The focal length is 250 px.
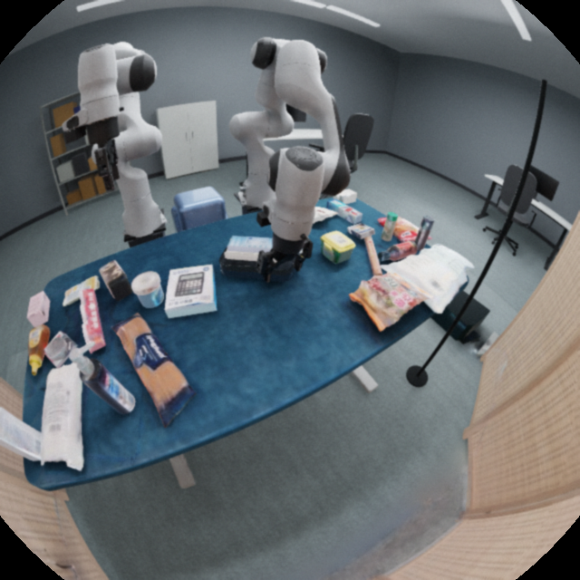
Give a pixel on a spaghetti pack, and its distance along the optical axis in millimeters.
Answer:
(155, 359), 442 millimeters

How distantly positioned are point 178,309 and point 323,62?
76.1cm

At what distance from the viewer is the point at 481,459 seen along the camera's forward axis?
73.6cm

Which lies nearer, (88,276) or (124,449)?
(124,449)

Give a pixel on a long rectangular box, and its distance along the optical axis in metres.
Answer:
(348, 212), 0.930 metres

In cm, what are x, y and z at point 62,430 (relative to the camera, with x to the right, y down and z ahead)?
(-42.8, 26.5, 28.4)

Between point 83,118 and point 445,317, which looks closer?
point 83,118

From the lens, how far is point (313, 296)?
630 mm

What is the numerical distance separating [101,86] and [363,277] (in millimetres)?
799

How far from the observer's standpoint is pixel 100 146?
0.36m

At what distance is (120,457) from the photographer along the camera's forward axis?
1.005 feet

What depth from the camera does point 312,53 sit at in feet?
1.33

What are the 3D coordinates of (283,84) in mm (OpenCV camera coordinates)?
(-15, -457, 434)

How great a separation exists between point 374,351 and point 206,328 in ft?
1.23

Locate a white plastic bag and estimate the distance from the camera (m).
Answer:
(444, 281), 0.632 m

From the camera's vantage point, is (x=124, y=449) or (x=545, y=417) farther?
(x=545, y=417)

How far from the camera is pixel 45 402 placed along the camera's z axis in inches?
12.33

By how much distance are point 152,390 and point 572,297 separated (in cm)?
137.4

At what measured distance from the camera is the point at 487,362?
46.95 inches

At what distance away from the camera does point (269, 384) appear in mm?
451
